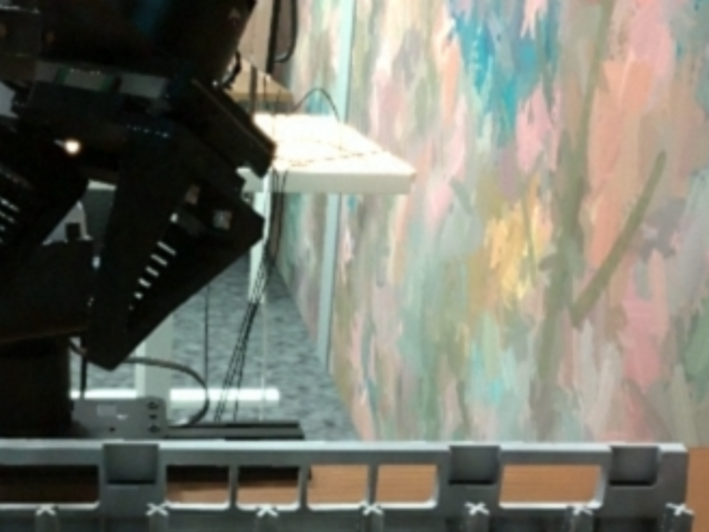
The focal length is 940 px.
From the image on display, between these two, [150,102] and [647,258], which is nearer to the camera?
[150,102]

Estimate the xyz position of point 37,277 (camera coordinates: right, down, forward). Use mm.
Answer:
(-199, 7, 573)

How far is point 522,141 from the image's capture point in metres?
1.428

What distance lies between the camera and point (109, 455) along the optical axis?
1.624 ft

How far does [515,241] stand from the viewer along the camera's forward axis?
1443 mm

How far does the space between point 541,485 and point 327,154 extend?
1255 millimetres

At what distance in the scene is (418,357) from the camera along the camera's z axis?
77.07 inches

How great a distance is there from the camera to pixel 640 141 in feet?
3.551

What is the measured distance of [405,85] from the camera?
6.856ft

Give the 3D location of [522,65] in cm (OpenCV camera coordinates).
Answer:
(24.5, -29.6, 143.6)

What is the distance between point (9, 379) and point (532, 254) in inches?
35.86

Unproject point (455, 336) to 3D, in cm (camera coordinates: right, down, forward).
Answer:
(17.7, 12.6, 172.0)

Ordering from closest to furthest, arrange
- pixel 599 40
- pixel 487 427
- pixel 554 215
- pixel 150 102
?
pixel 150 102 → pixel 599 40 → pixel 554 215 → pixel 487 427

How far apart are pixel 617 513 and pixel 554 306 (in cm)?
75.5

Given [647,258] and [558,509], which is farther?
[647,258]

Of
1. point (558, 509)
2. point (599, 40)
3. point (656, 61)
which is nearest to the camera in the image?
point (558, 509)

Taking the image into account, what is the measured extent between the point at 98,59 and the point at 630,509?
0.401 metres

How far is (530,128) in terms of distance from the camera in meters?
1.396

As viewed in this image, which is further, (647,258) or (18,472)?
(647,258)

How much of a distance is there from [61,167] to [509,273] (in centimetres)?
114.5

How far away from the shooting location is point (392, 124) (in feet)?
7.177

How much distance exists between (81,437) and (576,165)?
81.0 centimetres

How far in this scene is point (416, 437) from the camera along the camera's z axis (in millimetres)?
1958
